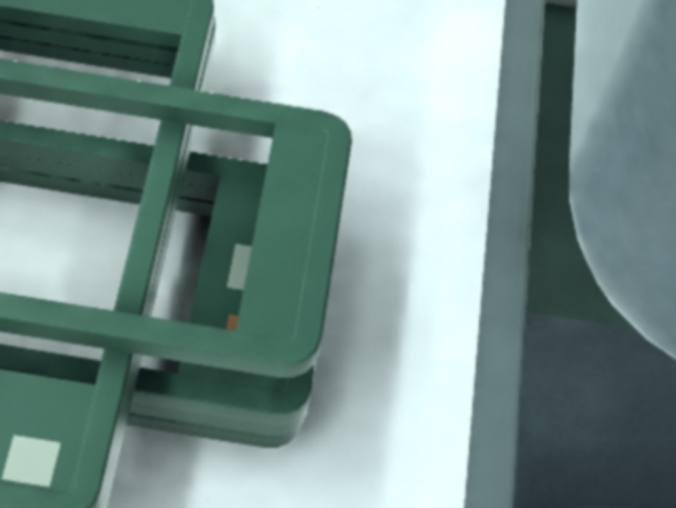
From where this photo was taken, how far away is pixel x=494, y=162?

Maybe 42.6 centimetres.

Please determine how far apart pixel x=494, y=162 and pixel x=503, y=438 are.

Roughly 9.3 centimetres in a straight line.

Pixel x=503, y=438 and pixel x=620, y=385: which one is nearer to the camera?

Pixel x=503, y=438, I think.

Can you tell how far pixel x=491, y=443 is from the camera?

Pixel x=491, y=443 sits about 37.5 centimetres away.

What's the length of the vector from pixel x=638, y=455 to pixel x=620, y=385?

~5.3 centimetres

